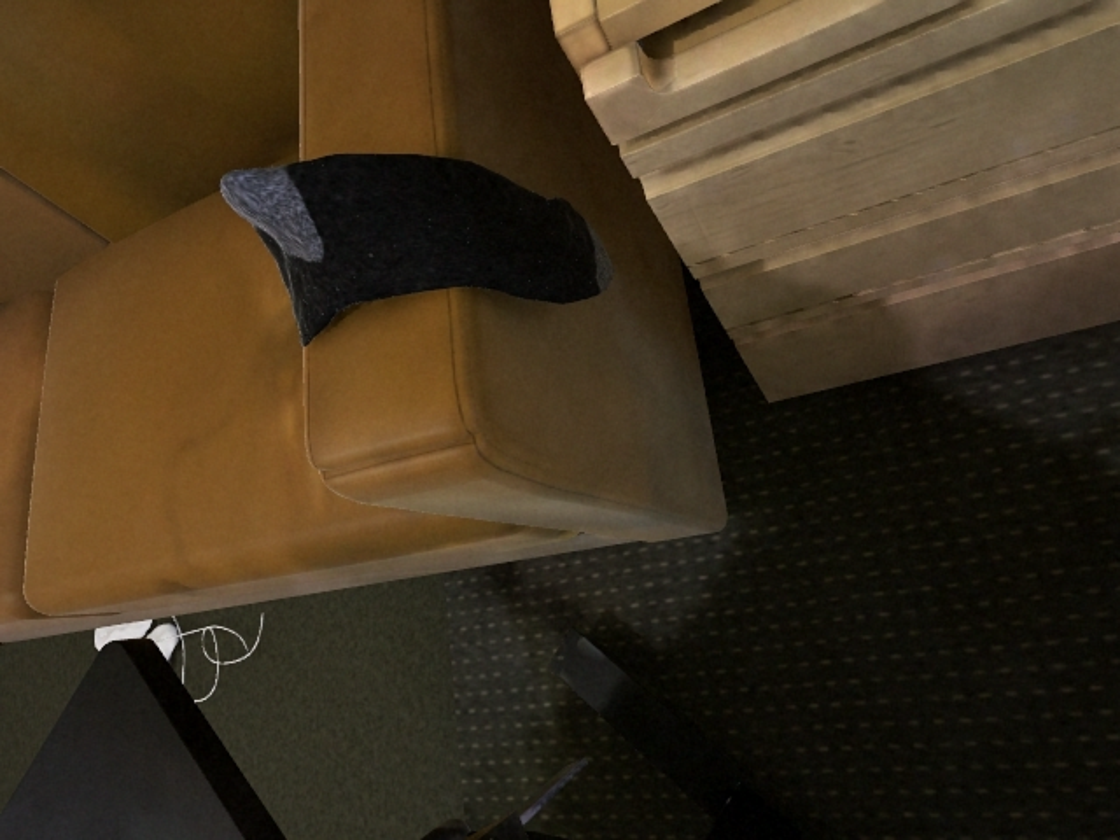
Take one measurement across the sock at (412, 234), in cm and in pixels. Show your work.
Actual size ≈ 16.5 cm
Edges: (275, 257), (572, 208)
Size in the image = √((572 - 275)² + (257 - 208)²) = 301 px
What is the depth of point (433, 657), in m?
1.09
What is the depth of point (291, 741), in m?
1.18
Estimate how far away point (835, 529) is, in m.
0.85
